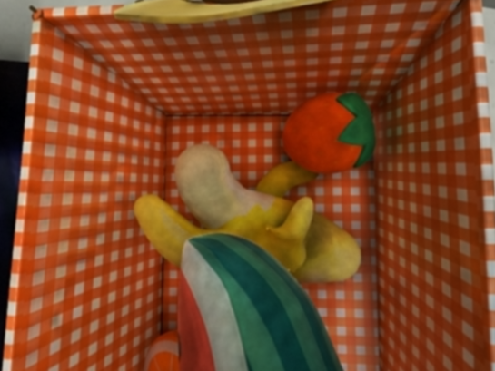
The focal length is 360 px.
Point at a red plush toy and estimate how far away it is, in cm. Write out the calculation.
Pixel: (347, 126)
Opposite edges: (282, 133), (374, 133)
Span in the image = 374 - 282 = 92 px
Real span ≈ 4.9 cm
Depth = focal length × real span / span in the image = 360 × 4.9 / 92 = 19.2 cm
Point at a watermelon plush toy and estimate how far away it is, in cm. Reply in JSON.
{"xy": [253, 334], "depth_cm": 9.7}
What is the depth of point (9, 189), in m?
0.239
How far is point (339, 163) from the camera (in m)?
0.188
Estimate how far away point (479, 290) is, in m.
0.121
